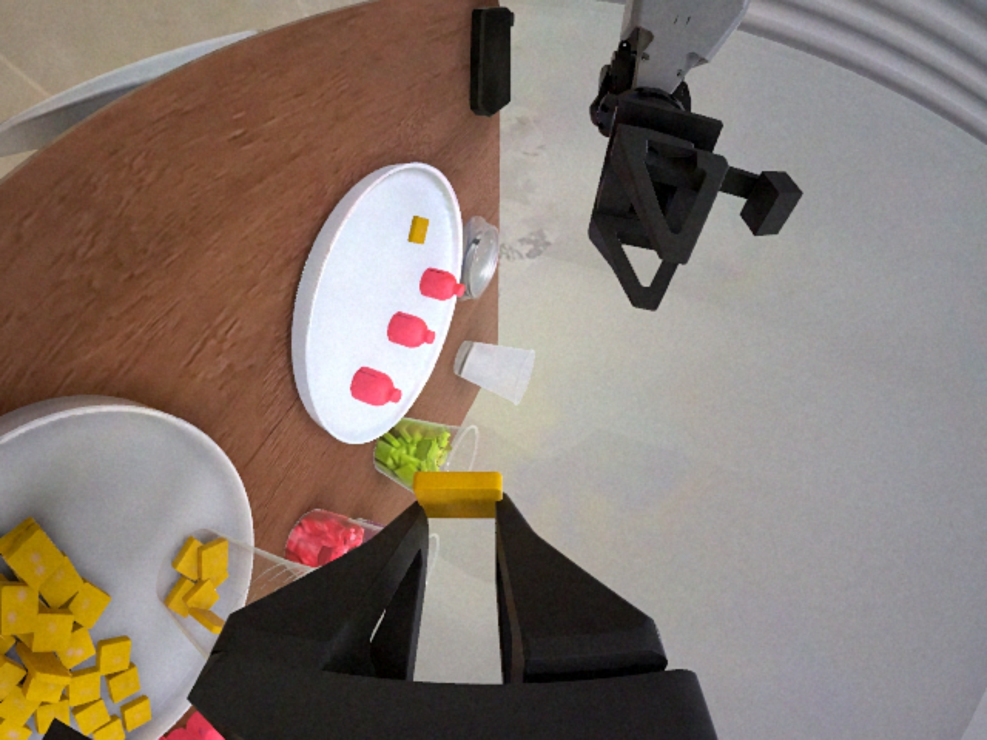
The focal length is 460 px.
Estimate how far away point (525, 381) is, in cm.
64.2
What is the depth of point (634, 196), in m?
0.223
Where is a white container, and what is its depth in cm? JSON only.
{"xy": [514, 364], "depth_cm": 57.9}
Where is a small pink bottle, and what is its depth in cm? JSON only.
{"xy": [366, 383], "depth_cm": 34.9}
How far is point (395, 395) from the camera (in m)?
0.351
